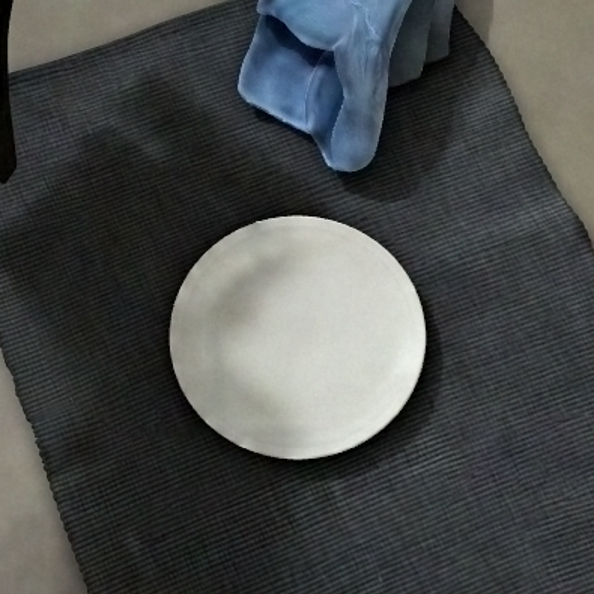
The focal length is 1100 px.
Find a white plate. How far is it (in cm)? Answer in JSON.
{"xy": [304, 373], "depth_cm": 60.0}
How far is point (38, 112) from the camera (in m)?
0.646
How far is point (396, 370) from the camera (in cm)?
60.2
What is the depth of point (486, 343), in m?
0.621
